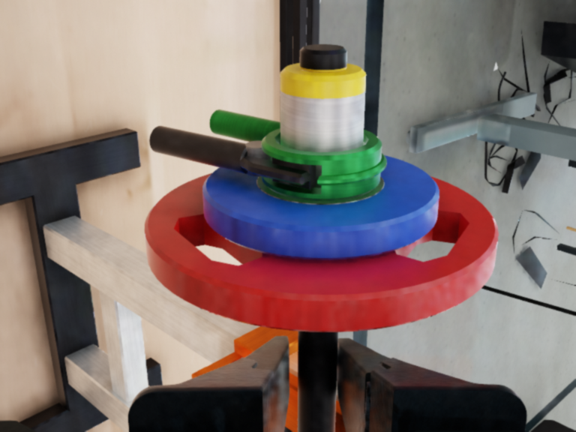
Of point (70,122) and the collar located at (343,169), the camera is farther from point (70,122).
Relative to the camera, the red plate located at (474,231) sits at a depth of 18 centimetres.
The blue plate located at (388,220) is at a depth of 16 centimetres.
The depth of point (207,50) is 43 centimetres.
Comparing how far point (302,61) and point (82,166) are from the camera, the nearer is point (302,61).
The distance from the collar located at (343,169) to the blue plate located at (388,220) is 2 centimetres.
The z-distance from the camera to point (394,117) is 200 centimetres.
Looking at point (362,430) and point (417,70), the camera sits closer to point (362,430).
